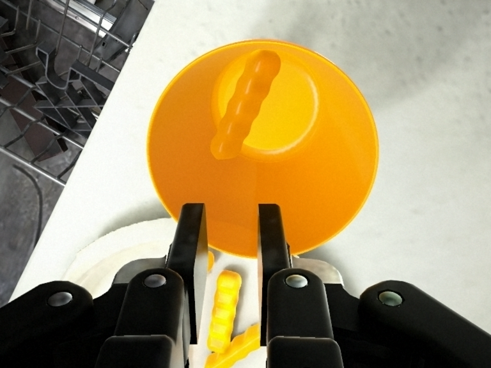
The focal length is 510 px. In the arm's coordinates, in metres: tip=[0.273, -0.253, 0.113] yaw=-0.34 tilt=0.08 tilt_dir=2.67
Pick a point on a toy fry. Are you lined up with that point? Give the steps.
Toy fry: at (257, 74)
Where the gripper would land: (251, 134)
Gap right in the image ≈ 0.004 m
Gap up in the image ≈ 0.036 m
Image right, in the arm's axes = (cos(yaw), sin(yaw)) = (cos(-0.34), sin(-0.34)) = (0.943, -0.333)
Image up, in the arm's axes = (-sin(yaw), cos(yaw)) = (0.333, 0.943)
Move = gap right × image right + gap up × image up = 0.004 × (0.943, -0.333) + 0.036 × (0.333, 0.943) = (0.016, 0.033) m
New position = tip + move = (0.273, -0.253) + (0.016, 0.033) = (0.289, -0.220) m
Length of the move = √(0.016² + 0.033²) = 0.037 m
Lined up (within 0.02 m)? 0.037 ≥ 0.02, so no
